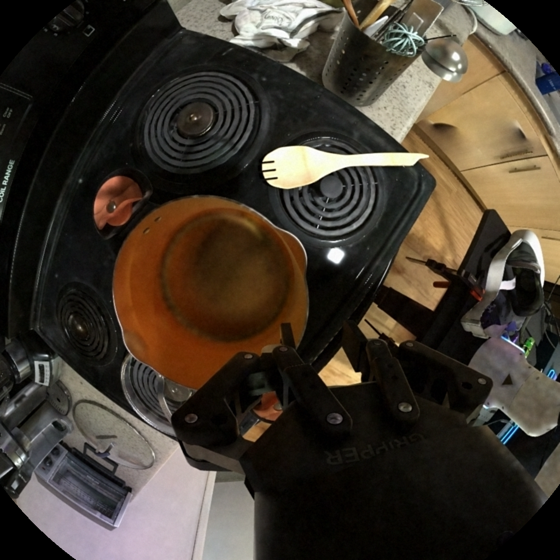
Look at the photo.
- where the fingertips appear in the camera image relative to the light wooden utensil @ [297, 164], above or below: below
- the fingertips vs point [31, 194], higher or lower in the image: lower
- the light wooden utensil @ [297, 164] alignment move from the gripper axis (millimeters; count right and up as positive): 5, 166
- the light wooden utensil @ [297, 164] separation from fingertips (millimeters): 251
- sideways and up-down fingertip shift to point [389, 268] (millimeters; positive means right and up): 195, 2
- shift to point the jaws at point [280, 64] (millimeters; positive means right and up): -19, 358
